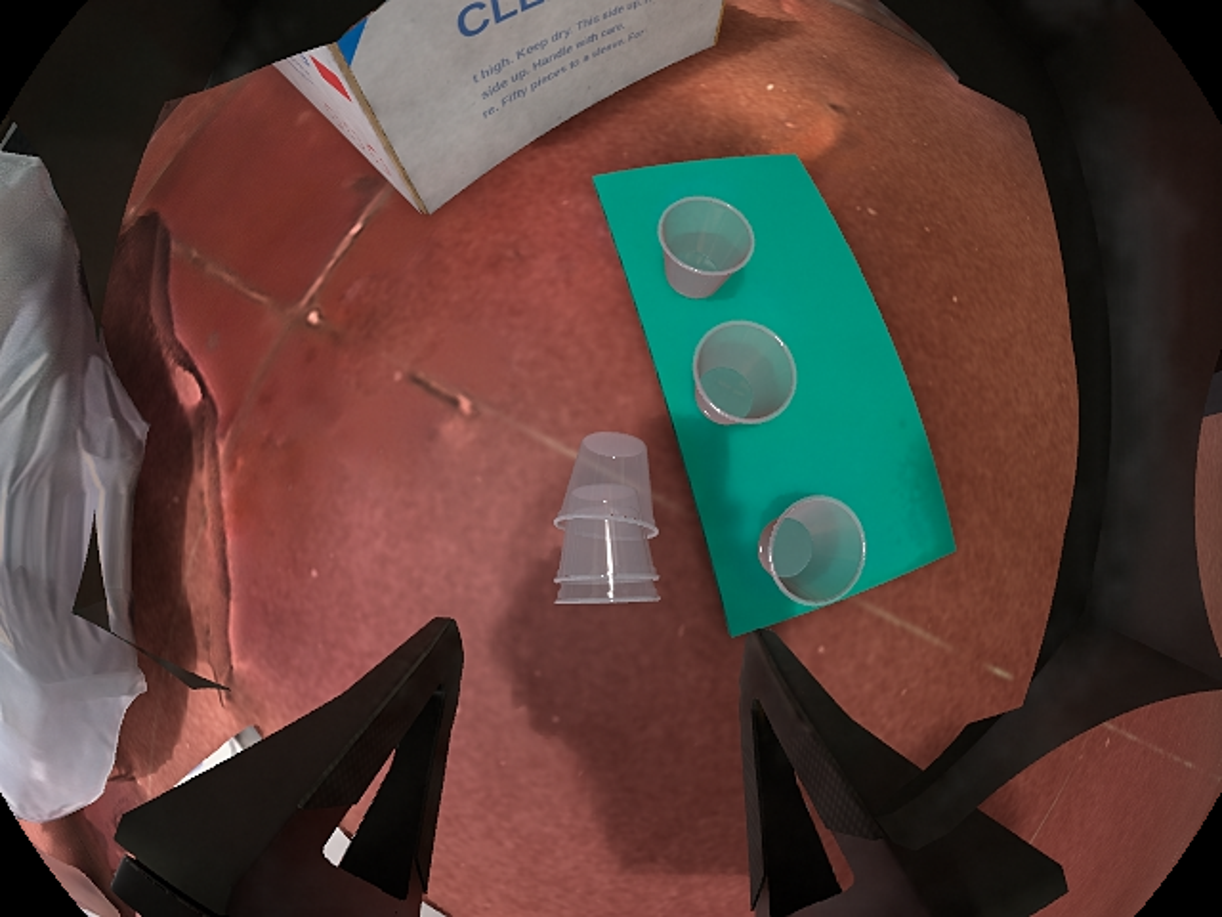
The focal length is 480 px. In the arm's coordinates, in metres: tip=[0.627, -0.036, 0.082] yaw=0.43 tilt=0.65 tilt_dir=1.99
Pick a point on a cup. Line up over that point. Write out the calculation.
Cup: pixel (757, 386)
Where the gripper would land: (603, 602)
Gap right in the picture ~ 0.062 m
Gap up in the picture ~ 0.090 m
Picture right, in the arm's axes = (cos(yaw), sin(yaw)) = (cos(0.43), sin(0.43)) = (0.909, 0.417)
Picture up, in the arm's axes = (-sin(yaw), cos(yaw)) = (-0.417, 0.909)
Move = gap right * picture right + gap up * picture up = 0.062 * (0.909, 0.417) + 0.090 * (-0.417, 0.909) = (0.019, 0.108) m
Goal = tip + move = (0.627, -0.036) + (0.019, 0.108) = (0.646, 0.072) m
Length of the move = sqrt(0.019**2 + 0.108**2) = 0.110 m
Lined up to begin with (within 0.02 m)? 0.110 >= 0.02, so no
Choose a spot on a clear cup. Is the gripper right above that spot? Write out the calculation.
Clear cup: pixel (833, 554)
Where the gripper would land: (603, 602)
Gap right in the picture ~ 0.094 m
Gap up in the picture ~ 0.017 m
Picture right, in the arm's axes = (cos(yaw), sin(yaw)) = (cos(0.43), sin(0.43)) = (0.909, 0.417)
Picture up, in the arm's axes = (-sin(yaw), cos(yaw)) = (-0.417, 0.909)
Move = gap right * picture right + gap up * picture up = 0.094 * (0.909, 0.417) + 0.017 * (-0.417, 0.909) = (0.078, 0.055) m
Goal = tip + move = (0.627, -0.036) + (0.078, 0.055) = (0.705, 0.019) m
Length of the move = sqrt(0.078**2 + 0.055**2) = 0.095 m
Lined up (within 0.02 m)? 0.095 >= 0.02, so no
